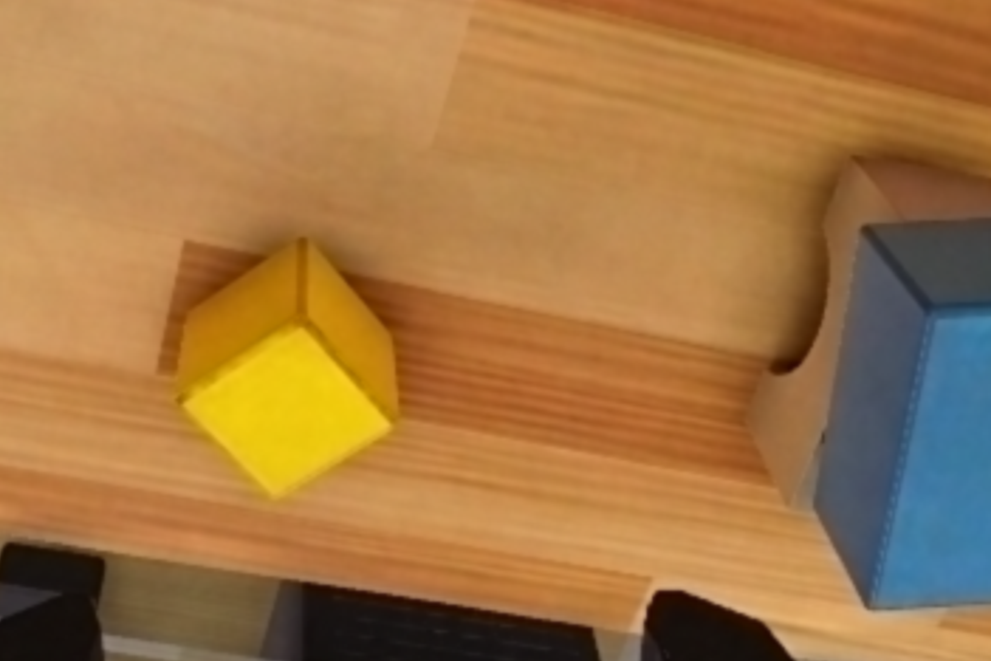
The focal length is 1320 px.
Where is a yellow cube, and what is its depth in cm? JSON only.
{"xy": [278, 362], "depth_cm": 22.8}
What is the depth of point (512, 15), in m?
0.231
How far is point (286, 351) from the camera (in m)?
0.227
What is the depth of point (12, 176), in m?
0.242
